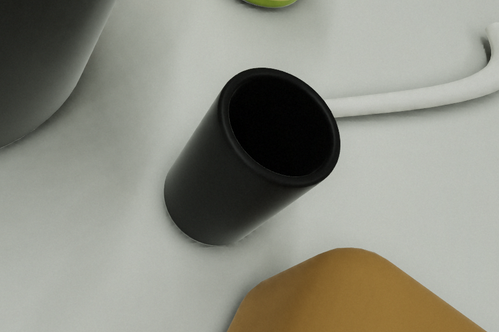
Q: Hey, how wide's the black beaker?
A: 2.8 centimeters
Q: Looking at this picture, how long is the black beaker?
(A) 8.5 centimeters
(B) 4.6 centimeters
A: (B) 4.6 centimeters
Q: Report the depth value at the black beaker.
(A) 20.8 centimeters
(B) 43.7 centimeters
(C) 9.9 centimeters
A: (C) 9.9 centimeters
